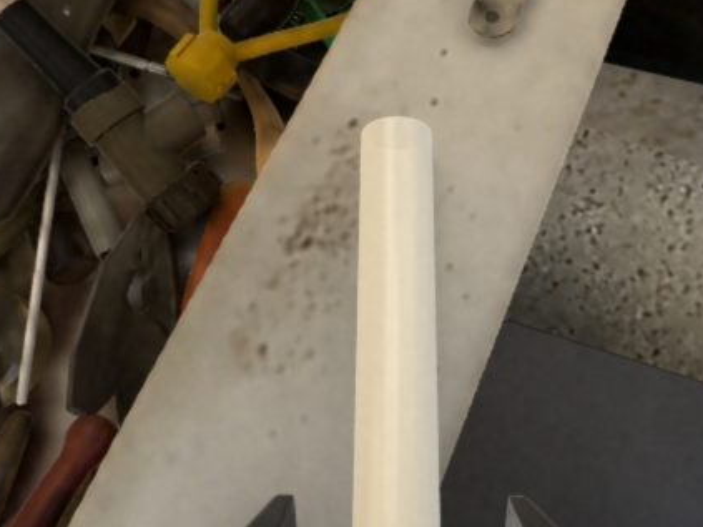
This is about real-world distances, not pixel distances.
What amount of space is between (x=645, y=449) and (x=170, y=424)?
0.49 m

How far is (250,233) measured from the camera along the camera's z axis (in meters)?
0.15

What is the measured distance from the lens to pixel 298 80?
31.8 centimetres

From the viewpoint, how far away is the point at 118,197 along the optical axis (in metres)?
0.32

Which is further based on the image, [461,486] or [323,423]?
[461,486]

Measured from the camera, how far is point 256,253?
6.00 inches

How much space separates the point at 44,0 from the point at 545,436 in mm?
467

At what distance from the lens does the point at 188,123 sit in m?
0.29

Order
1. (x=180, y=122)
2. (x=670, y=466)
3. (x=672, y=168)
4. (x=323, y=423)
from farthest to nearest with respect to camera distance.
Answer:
(x=672, y=168) → (x=670, y=466) → (x=180, y=122) → (x=323, y=423)

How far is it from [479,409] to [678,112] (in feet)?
1.97

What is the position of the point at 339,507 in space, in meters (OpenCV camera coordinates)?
(-0.002, 0.050, 0.133)

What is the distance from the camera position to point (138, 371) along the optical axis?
275 mm

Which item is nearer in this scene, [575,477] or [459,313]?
[459,313]

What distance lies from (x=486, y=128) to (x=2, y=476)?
240 mm

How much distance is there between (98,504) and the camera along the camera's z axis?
0.14 meters

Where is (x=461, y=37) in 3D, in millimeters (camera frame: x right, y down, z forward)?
(29, -60, 167)

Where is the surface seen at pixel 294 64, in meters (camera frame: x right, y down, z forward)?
(-0.028, -0.099, 0.319)

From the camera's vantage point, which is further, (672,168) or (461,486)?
(672,168)

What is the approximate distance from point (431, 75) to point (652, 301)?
0.75 meters

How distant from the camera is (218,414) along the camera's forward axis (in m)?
0.14

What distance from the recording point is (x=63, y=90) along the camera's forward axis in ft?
0.91

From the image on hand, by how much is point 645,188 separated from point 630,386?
41.0 cm

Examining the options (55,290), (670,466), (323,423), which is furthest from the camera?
(670,466)
